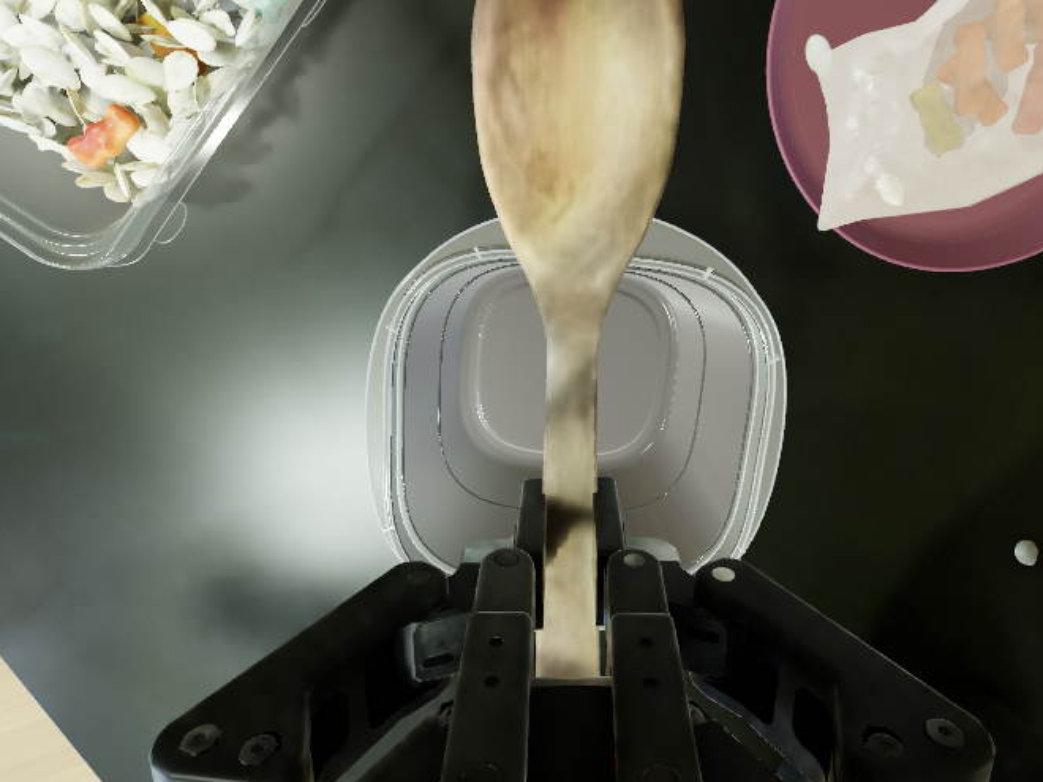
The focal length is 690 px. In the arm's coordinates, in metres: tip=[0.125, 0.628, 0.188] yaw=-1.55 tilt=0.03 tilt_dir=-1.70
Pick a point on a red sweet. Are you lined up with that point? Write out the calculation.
Red sweet: pixel (114, 139)
Spot straight below the gripper: (558, 350)
Error right in the picture ~ -0.178 m
Error up in the picture ~ 0.100 m
Picture right, in the arm's axes = (cos(yaw), sin(yaw)) = (cos(-1.55), sin(-1.55)) = (0.021, -1.000)
Picture up, in the arm's axes = (-sin(yaw), cos(yaw)) = (1.000, 0.021)
Move = error right * picture right + error up * picture up = -0.178 * (0.021, -1.000) + 0.100 * (1.000, 0.021) = (0.096, 0.180) m
Target = tip + move = (0.125, 0.628) + (0.096, 0.180) = (0.221, 0.808) m
Length of the move = sqrt(0.096**2 + 0.180**2) = 0.204 m
Lined up (within 0.02 m)? 0.204 >= 0.02, so no
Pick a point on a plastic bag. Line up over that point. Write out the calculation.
Plastic bag: pixel (1013, 49)
Spot straight below the gripper: (558, 350)
Error right in the picture ~ 0.183 m
Error up in the picture ~ 0.135 m
Picture right, in the arm's axes = (cos(yaw), sin(yaw)) = (cos(-1.55), sin(-1.55)) = (0.021, -1.000)
Picture up, in the arm's axes = (-sin(yaw), cos(yaw)) = (1.000, 0.021)
Move = error right * picture right + error up * picture up = 0.183 * (0.021, -1.000) + 0.135 * (1.000, 0.021) = (0.139, -0.180) m
Target = tip + move = (0.125, 0.628) + (0.139, -0.180) = (0.264, 0.448) m
Length of the move = sqrt(0.139**2 + (-0.180)**2) = 0.227 m
Lined up already (within 0.02 m)? 0.227 >= 0.02, so no
